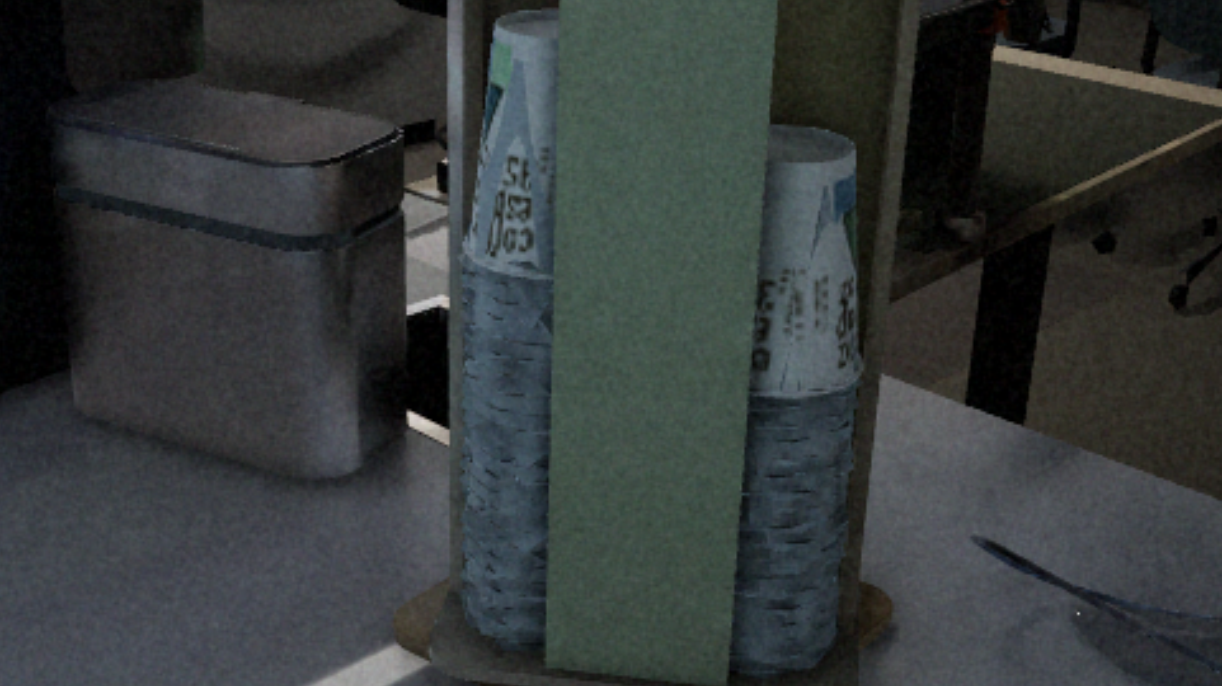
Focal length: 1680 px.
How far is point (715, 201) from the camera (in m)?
0.756
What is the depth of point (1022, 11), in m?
1.535
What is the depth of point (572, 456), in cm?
81.7
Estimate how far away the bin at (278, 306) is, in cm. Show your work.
Physical size ~ 25.3 cm
Edge pixels: (224, 89), (230, 457)
Size in the image = sqrt((230 - 224)**2 + (457 - 89)**2) = 368 px
Distance = focal length * physical size / size in the image = 1680 * 25.3 / 368 = 115.5 cm
